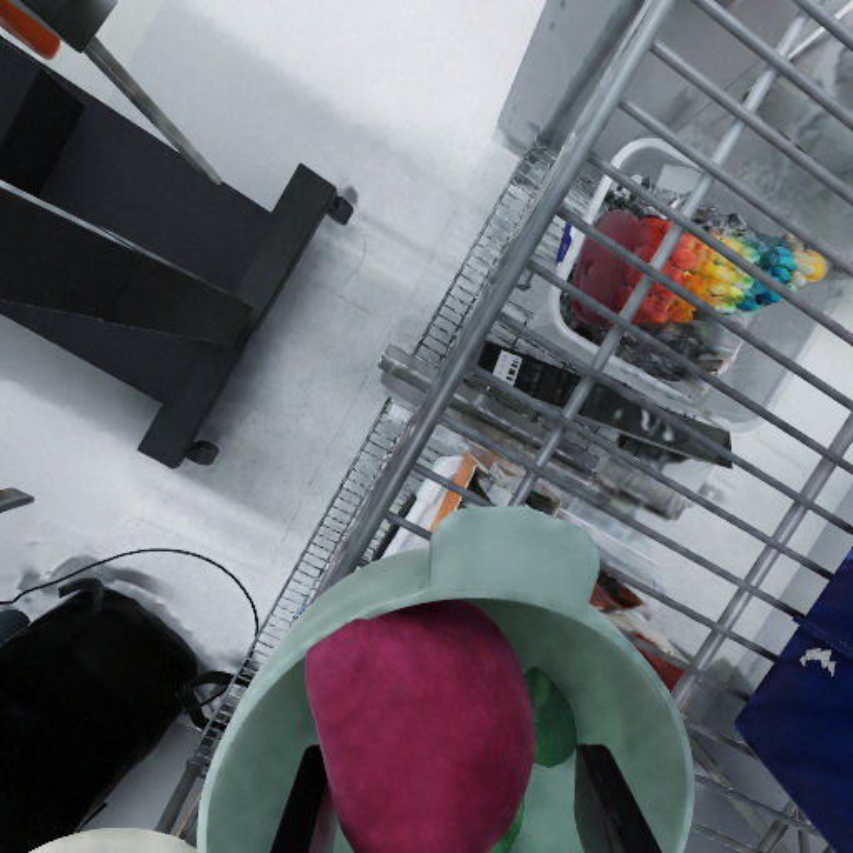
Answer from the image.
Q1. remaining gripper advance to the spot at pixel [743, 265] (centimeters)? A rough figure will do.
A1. 5 cm

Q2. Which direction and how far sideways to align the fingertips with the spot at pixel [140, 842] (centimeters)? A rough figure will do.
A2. left 11 cm

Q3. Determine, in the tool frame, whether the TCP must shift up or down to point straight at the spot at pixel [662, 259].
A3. up

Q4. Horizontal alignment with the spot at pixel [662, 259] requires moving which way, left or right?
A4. right

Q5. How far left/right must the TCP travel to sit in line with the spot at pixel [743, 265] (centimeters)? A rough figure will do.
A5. right 11 cm

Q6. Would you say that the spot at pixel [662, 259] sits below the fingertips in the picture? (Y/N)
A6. N

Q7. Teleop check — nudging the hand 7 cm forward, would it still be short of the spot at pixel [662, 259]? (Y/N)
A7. N

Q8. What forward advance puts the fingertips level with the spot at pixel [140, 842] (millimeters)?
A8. 31 mm

